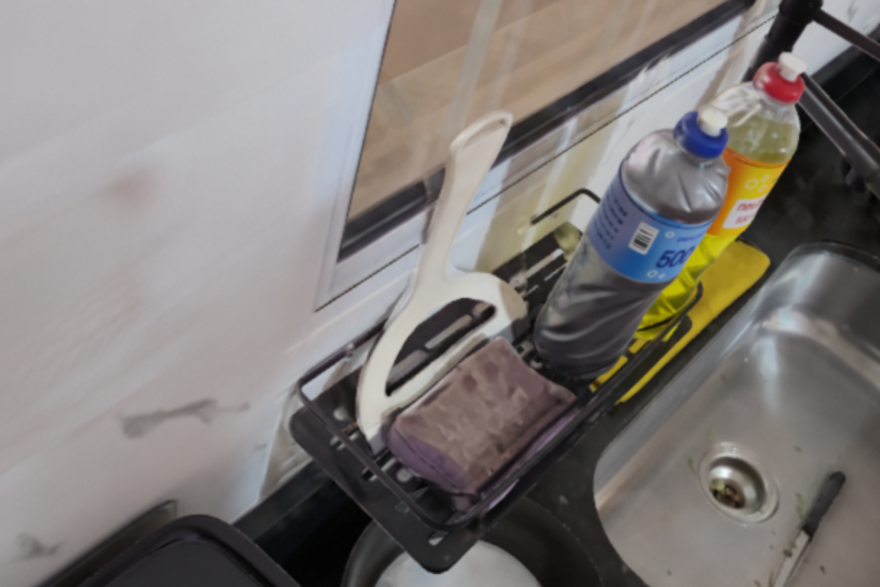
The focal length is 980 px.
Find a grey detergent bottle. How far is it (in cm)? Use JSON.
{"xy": [656, 214], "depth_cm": 56.6}
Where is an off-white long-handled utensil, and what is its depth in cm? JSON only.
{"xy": [445, 224], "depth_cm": 58.8}
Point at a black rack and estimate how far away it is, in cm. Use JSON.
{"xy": [341, 460], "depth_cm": 60.0}
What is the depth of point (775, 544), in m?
1.073
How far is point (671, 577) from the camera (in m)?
1.009
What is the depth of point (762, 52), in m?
0.828
